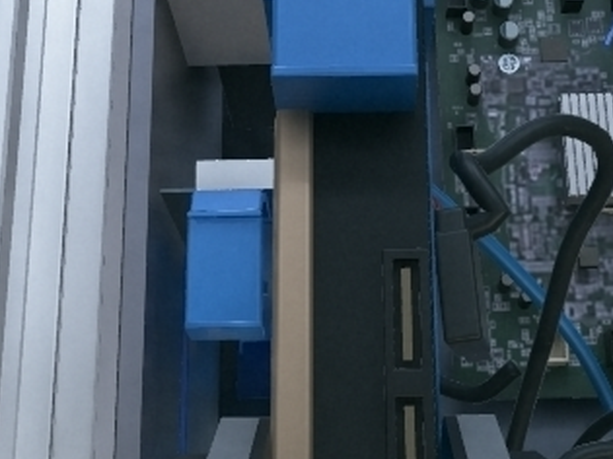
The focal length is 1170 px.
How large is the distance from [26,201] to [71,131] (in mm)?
34

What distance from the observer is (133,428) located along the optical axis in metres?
0.270

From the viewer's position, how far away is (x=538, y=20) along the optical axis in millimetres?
462

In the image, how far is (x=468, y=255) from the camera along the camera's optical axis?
8.76 inches

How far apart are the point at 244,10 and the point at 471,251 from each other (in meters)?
0.127

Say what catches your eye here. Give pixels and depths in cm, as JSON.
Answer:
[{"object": "black wire", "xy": [594, 135], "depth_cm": 25.0}, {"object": "disk power plug", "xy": [473, 321], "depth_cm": 21.8}]

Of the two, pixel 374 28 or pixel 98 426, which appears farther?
pixel 98 426

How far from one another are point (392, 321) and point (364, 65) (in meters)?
0.031

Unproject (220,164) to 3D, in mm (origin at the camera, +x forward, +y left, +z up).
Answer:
(295, 22, 16)

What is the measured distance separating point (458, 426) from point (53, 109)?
0.362 metres

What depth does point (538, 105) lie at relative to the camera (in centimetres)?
45.1

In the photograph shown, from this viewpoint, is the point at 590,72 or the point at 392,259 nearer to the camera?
the point at 392,259

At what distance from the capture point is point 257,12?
322mm

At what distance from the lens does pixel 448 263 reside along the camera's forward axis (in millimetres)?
223

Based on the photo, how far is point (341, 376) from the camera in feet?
0.463

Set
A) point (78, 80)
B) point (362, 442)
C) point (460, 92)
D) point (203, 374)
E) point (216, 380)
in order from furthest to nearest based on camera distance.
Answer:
1. point (78, 80)
2. point (460, 92)
3. point (216, 380)
4. point (203, 374)
5. point (362, 442)

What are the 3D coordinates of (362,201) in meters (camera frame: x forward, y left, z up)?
(0.148, -0.007, 0.004)

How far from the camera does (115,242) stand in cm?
46.5
